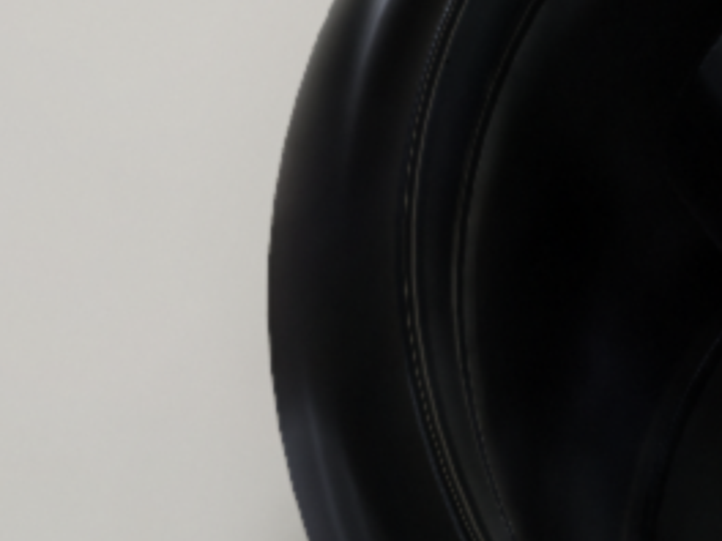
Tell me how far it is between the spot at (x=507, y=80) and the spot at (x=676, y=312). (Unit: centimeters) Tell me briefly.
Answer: Somewhere around 4.8 centimetres.
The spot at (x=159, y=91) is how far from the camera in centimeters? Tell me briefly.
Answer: Close to 60.8 centimetres.
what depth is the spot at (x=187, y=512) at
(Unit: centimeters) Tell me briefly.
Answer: That's 58.0 centimetres.
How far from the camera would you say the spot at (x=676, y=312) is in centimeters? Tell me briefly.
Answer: About 58.9 centimetres.
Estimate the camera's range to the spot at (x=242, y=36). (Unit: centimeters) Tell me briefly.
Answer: It's 61.2 centimetres away.
